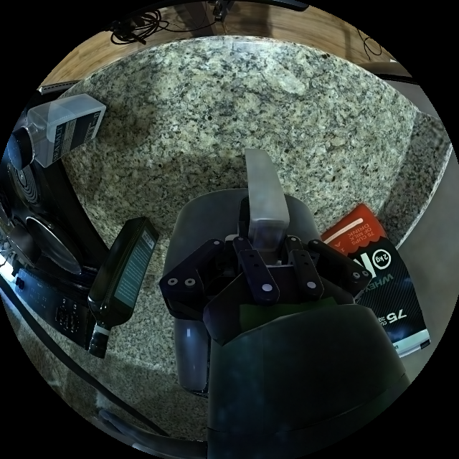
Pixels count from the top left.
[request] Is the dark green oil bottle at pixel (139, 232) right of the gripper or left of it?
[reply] left
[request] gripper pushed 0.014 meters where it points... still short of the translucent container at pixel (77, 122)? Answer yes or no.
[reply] yes
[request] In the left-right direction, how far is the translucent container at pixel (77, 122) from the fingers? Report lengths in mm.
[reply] left 248 millimeters
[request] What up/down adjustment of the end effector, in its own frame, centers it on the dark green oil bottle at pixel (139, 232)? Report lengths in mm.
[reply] down 63 millimeters
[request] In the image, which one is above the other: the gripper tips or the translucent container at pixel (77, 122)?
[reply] the translucent container at pixel (77, 122)
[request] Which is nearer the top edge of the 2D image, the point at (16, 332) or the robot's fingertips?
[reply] the robot's fingertips
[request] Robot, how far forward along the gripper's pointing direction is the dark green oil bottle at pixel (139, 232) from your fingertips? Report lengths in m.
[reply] approximately 0.120 meters
